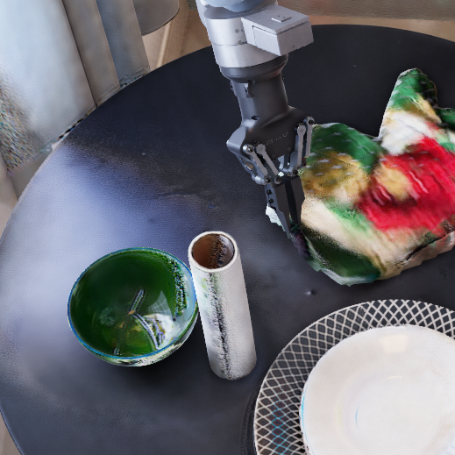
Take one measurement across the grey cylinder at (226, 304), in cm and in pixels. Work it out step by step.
True span ≈ 4.8 cm
Edges: (199, 310), (247, 300)
Span in pixels = √((247 - 199)² + (310 - 300)²) = 49 px
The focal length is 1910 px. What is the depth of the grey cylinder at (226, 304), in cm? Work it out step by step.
Distance = focal length × true span / span in pixels = 1910 × 4.8 / 49 = 187.1 cm
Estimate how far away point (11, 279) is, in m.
2.048
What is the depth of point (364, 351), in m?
1.926
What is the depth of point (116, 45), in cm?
230.0
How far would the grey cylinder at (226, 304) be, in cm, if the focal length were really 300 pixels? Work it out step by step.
Distance = focal length × true span / span in pixels = 300 × 4.8 / 49 = 29.4 cm
